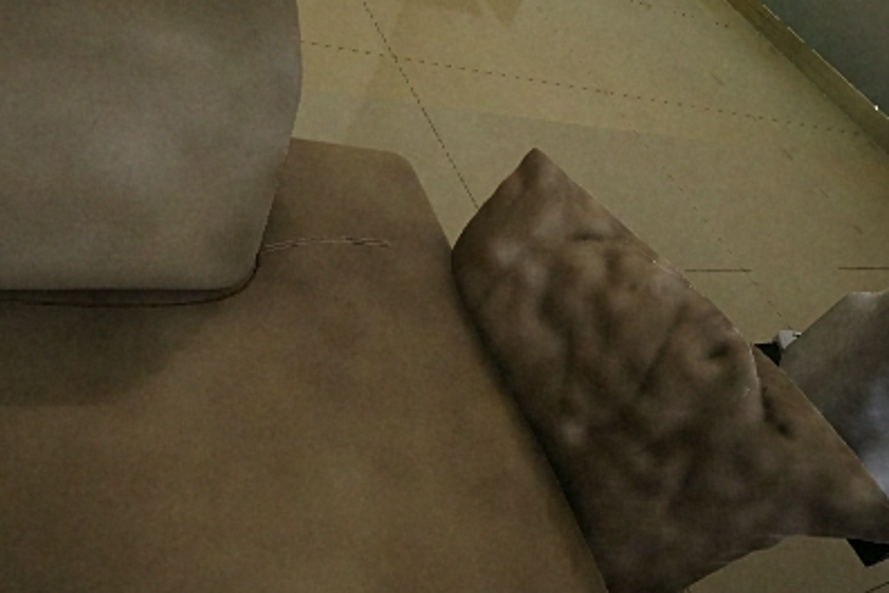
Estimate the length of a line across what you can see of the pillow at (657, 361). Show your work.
Real size ≈ 30.0 cm
Endpoints: (560, 166), (752, 552)
Size in the image = √((752 - 560)² + (552 - 166)²) = 431 px
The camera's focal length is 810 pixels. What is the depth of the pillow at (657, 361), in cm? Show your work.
Distance from the camera = focal length × real size / size in the image = 810 × 30.0 / 431 = 56.4 cm
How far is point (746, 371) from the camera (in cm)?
51.2
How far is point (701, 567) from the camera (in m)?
0.55
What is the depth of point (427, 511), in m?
0.47
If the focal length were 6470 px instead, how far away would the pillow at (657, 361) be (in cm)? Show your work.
Distance from the camera = focal length × real size / size in the image = 6470 × 30.0 / 431 = 450.3 cm
